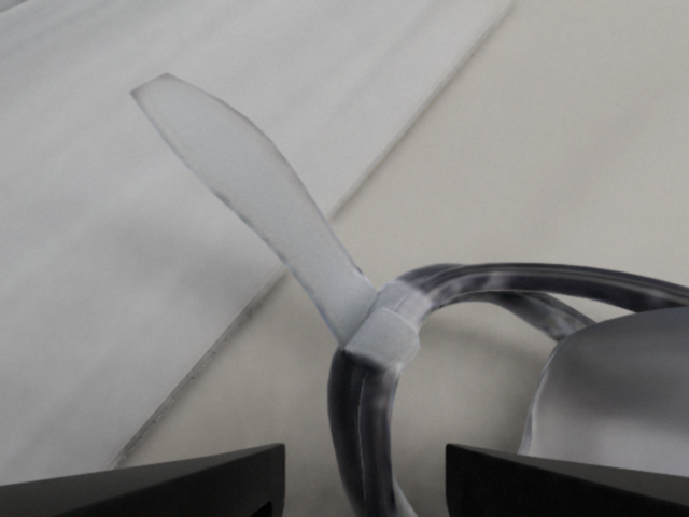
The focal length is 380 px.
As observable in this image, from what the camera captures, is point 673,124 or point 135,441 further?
point 673,124

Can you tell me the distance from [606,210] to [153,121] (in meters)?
0.223

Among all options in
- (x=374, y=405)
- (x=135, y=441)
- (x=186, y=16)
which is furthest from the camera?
(x=186, y=16)

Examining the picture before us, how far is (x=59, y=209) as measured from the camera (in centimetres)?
21.5

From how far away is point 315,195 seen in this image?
22.1cm

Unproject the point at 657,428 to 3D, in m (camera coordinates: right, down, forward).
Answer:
(0.073, 0.040, 0.087)

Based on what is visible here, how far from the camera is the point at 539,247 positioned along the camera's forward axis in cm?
20.3

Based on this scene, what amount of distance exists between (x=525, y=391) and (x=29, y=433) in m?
0.231

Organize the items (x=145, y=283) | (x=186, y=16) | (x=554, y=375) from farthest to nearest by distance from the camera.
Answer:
(x=186, y=16), (x=145, y=283), (x=554, y=375)

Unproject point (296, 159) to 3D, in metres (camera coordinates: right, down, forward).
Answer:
(-0.028, -0.059, 0.230)

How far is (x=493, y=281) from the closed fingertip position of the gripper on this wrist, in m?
0.062

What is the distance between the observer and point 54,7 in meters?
0.286

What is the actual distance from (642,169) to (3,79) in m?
0.387

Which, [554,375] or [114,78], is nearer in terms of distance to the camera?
[554,375]

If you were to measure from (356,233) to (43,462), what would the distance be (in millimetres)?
184

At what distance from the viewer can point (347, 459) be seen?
10.6 cm

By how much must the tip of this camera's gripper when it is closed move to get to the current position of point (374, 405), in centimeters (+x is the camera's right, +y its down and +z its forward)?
(0.2, -1.5, 0.2)

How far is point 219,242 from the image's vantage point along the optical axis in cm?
21.2

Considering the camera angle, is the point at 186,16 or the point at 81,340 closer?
the point at 81,340

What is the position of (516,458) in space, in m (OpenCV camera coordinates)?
(0.028, 0.032, 0.060)

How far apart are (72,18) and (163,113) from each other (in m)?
0.248

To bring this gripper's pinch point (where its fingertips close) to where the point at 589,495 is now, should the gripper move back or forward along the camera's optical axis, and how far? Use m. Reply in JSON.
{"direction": "back", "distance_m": 0.055}

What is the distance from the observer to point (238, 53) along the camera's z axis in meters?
0.249

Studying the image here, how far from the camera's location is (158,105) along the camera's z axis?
0.320ft

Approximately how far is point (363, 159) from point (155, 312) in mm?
143

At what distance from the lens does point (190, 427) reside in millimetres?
184

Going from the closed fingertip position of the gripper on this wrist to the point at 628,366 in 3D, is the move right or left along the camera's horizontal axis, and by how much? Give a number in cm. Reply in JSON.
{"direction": "right", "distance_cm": 7.0}
